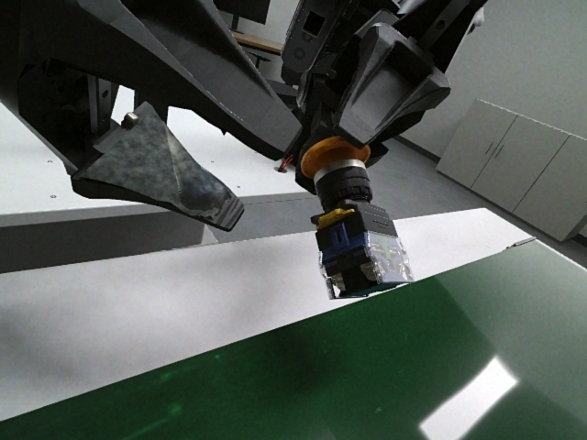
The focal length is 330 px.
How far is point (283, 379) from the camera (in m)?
0.164
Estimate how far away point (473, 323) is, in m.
0.251
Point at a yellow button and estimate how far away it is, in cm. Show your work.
Position in the image: (343, 235)
Edge pixels: (326, 138), (372, 293)
Size in the image = √((372 - 326)² + (293 - 138)²) = 162 px
Physical size ≈ 7.5 cm
Depth = focal length × physical size / size in the image = 330 × 7.5 / 162 = 15.3 cm
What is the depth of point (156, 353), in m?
0.228
